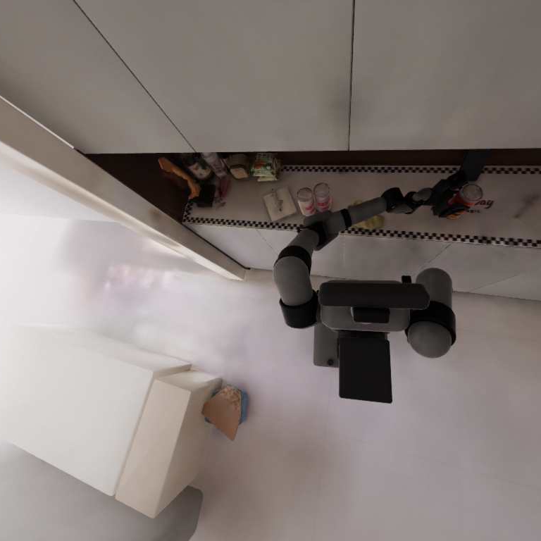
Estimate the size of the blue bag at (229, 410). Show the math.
Physical size ≈ 29.8 cm
Opposite edges: (211, 396), (244, 421)
Size in pixels = √((244 − 211)² + (421 − 396)²) = 41 px
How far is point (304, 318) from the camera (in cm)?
53.9
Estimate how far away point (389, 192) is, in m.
0.72
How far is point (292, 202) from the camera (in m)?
1.02
